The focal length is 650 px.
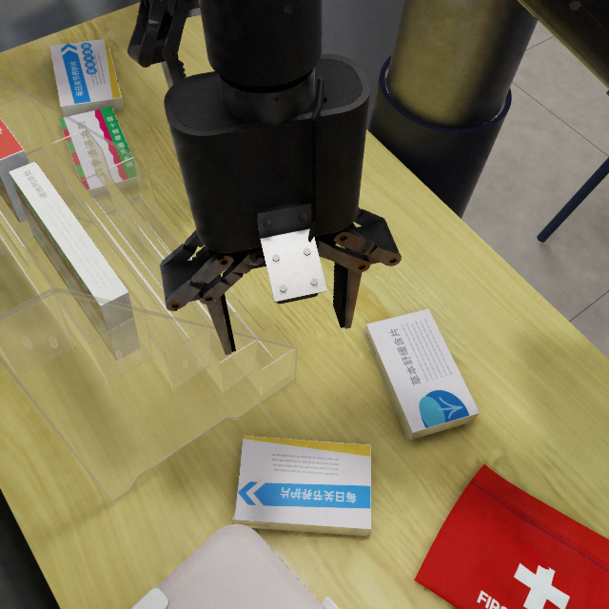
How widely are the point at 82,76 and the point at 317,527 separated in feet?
2.174

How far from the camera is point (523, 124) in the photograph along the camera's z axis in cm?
201.4

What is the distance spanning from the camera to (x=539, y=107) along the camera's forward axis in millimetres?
2063

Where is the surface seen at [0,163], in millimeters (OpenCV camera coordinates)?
(-216, -100, 461)

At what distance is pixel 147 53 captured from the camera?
0.473m

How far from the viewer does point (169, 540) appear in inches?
23.13

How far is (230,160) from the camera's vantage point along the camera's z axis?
288mm

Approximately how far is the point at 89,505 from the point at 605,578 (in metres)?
0.475

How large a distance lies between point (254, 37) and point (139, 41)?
290mm

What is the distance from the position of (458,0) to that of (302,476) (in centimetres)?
51.8

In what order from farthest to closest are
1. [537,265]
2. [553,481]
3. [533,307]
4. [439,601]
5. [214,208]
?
[537,265] → [533,307] → [553,481] → [439,601] → [214,208]

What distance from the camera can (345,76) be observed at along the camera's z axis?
0.296m

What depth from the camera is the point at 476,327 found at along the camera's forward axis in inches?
28.90

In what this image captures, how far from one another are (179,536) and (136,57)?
40.7 cm

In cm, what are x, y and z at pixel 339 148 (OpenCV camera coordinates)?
(1.6, -7.1, 29.8)

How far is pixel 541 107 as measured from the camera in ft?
6.771

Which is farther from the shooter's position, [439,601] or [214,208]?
[439,601]

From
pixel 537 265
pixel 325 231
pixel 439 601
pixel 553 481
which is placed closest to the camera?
pixel 325 231

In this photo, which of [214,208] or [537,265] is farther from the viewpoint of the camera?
[537,265]

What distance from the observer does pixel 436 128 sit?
82.5 cm

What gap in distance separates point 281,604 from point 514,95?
1.990 metres

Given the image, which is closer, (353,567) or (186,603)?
(186,603)

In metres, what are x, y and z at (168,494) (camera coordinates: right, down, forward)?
(-0.127, 0.178, 0.610)
